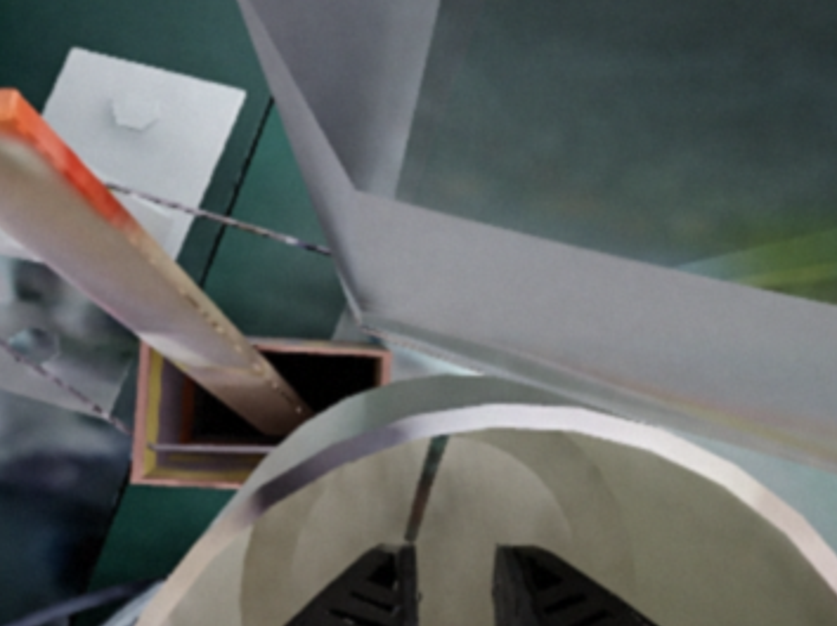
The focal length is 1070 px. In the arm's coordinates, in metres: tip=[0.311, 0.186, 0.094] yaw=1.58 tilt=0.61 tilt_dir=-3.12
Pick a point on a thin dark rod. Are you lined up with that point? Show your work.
Thin dark rod: pixel (426, 483)
Spot straight below the gripper: (421, 491)
Error right in the picture ≈ 0.000 m
Error up in the picture ≈ 0.002 m
Picture right, in the arm's axes = (cos(yaw), sin(yaw)) = (cos(1.58), sin(1.58)) = (-0.009, 1.000)
Picture up, in the arm's axes = (-sin(yaw), cos(yaw)) = (-1.000, -0.009)
Move = error right × picture right + error up × picture up = 0.000 × (-0.009, 1.000) + 0.002 × (-1.000, -0.009) = (-0.002, 0.000) m
New position = tip + move = (0.311, 0.186) + (-0.002, 0.000) = (0.309, 0.186) m
Distance to move = √((-0.002)² + 0.000²) = 0.002 m
Lined up (within 0.02 m)? 0.002 < 0.02, so yes
